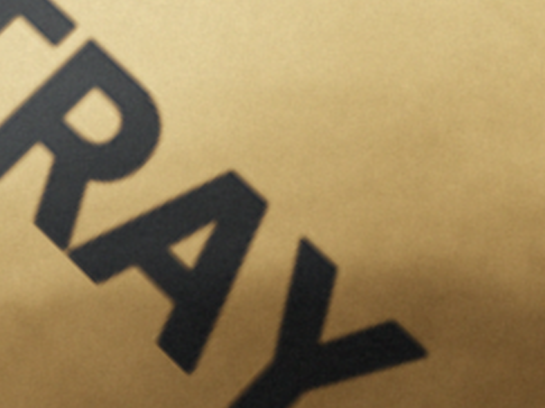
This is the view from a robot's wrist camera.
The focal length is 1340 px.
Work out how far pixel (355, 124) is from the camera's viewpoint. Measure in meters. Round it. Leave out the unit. 0.10
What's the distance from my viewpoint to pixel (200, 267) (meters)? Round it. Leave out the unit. 0.09
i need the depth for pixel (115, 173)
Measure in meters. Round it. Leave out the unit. 0.10
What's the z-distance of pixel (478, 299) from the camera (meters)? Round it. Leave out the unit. 0.09
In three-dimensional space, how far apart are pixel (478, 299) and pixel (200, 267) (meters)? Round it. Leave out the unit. 0.02
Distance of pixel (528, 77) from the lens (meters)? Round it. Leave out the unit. 0.10
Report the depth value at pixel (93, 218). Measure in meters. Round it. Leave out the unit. 0.09
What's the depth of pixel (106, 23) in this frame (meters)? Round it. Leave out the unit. 0.10
